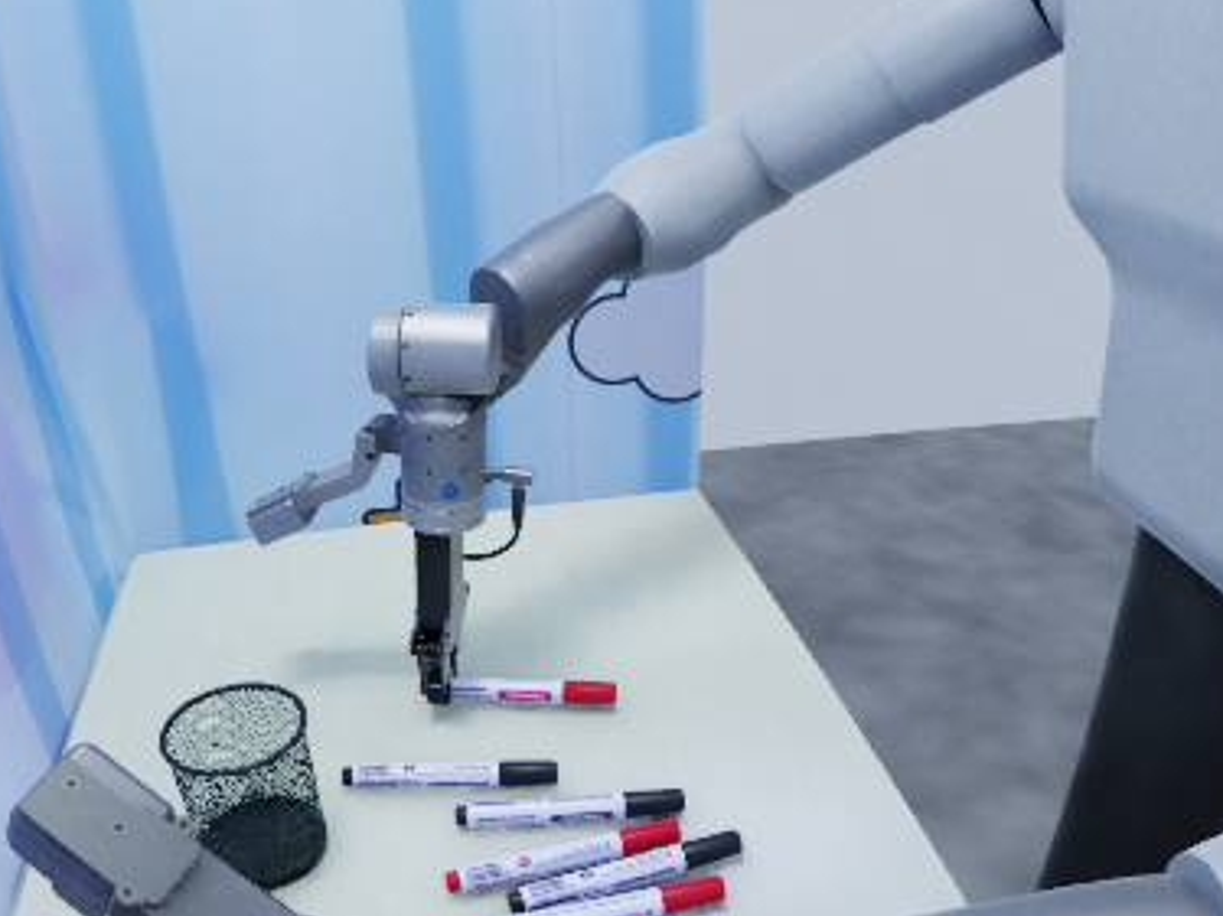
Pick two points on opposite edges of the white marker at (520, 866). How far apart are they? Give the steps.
Actual span ≈ 10.8 cm
Edge pixels: (447, 883), (622, 844)
Span in pixels = √((622 - 447)² + (883 - 844)²) = 179 px
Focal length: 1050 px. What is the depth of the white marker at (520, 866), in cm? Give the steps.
Depth = focal length × actual span / span in pixels = 1050 × 10.8 / 179 = 63.4 cm
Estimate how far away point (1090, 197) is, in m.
0.483
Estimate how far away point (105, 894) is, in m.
0.289
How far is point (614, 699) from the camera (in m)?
0.752
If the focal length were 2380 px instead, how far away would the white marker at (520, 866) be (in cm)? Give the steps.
Depth = focal length × actual span / span in pixels = 2380 × 10.8 / 179 = 143.6 cm
